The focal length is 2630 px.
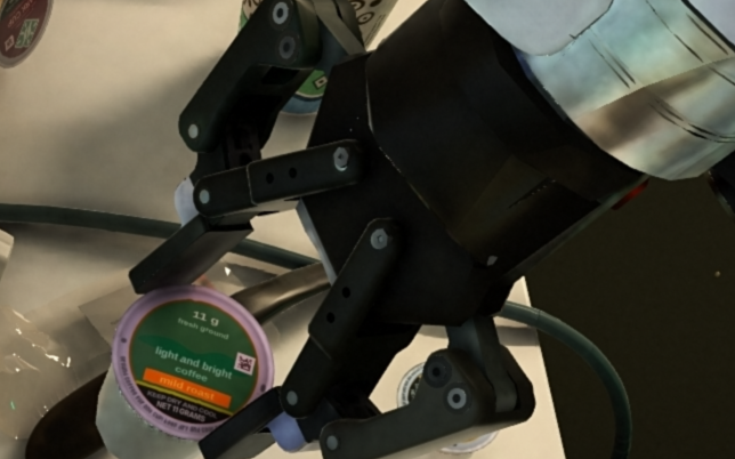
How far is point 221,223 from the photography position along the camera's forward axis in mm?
767

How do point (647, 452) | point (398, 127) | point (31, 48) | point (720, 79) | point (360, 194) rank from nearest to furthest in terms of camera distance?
point (720, 79) < point (398, 127) < point (360, 194) < point (31, 48) < point (647, 452)

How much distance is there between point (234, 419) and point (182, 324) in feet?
0.13

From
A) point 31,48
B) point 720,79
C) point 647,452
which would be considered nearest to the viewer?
point 720,79

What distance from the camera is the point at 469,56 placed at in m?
0.66

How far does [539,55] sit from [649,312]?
1815 mm

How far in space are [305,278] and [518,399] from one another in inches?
21.12

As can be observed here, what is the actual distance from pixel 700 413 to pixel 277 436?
1671 millimetres

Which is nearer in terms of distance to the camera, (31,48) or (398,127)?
(398,127)

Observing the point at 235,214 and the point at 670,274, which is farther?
the point at 670,274

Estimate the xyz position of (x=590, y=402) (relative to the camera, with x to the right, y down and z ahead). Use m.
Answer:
(0.200, 0.155, 2.359)

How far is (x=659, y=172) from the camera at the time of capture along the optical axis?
658mm

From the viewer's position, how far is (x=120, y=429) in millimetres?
789

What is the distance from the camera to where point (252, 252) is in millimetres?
1261

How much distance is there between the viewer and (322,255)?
0.74 metres

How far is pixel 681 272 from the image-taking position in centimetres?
247.7

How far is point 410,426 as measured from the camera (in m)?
0.71

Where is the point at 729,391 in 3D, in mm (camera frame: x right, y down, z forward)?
(333, 148, 2409)

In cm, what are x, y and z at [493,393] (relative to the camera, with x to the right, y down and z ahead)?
(3.4, 4.4, 70.2)

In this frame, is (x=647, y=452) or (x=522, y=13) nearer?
(x=522, y=13)

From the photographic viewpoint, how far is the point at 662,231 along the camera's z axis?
2.50 m

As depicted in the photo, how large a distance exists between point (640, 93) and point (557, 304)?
5.859 feet

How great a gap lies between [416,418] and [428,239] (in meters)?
0.05
